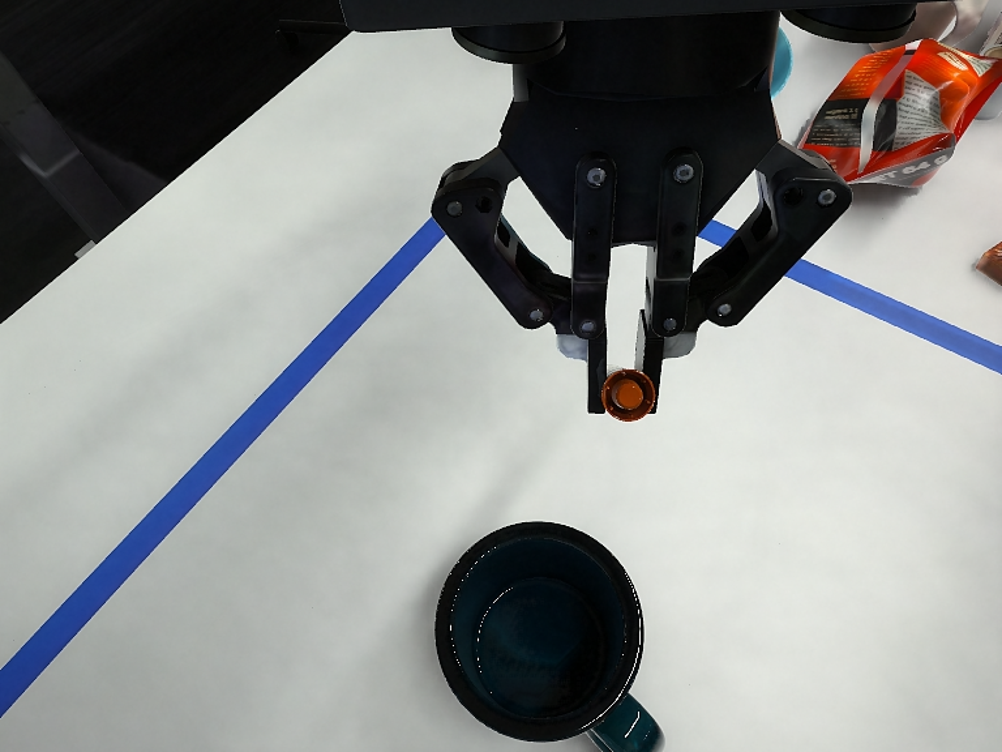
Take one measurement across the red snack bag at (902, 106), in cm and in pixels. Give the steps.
Physical span ≈ 13.7 cm
Opposite edges: (851, 183), (944, 44)
Apparent span = √((944 - 851)² + (183 - 44)²) = 167 px
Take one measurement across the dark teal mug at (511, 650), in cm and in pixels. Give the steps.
Physical span ≈ 10.1 cm
Opposite edges: (439, 664), (644, 627)
Apparent span = √((644 - 439)² + (664 - 627)²) = 208 px
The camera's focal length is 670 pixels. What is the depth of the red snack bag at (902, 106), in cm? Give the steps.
Depth = focal length · physical span / apparent span = 670 · 13.7 / 167 = 55.0 cm
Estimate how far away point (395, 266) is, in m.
0.565
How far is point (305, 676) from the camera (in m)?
0.413
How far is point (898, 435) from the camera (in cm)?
46.6
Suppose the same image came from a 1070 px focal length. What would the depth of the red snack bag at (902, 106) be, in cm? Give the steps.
Depth = focal length · physical span / apparent span = 1070 · 13.7 / 167 = 87.8 cm
